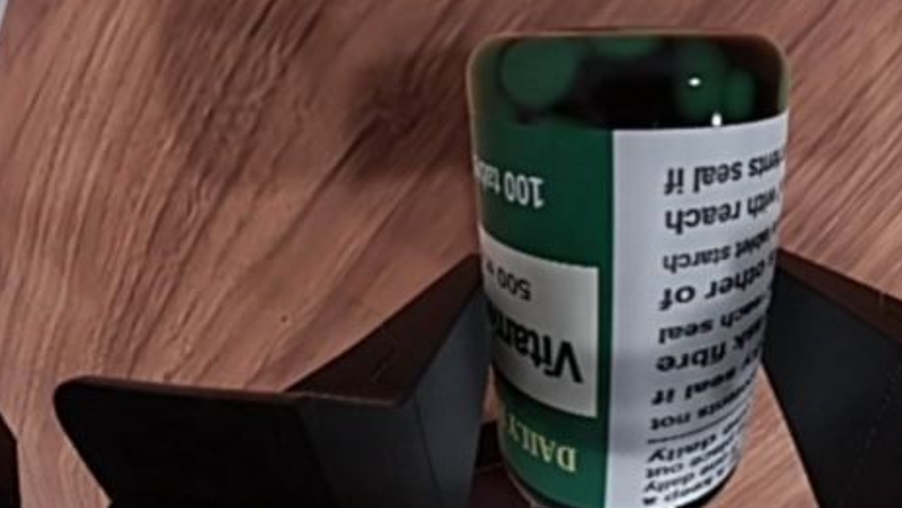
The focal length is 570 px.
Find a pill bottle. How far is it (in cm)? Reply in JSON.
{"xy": [629, 311], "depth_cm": 7.1}
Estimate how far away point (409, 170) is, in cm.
15.1
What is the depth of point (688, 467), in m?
0.082
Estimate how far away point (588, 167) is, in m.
0.066
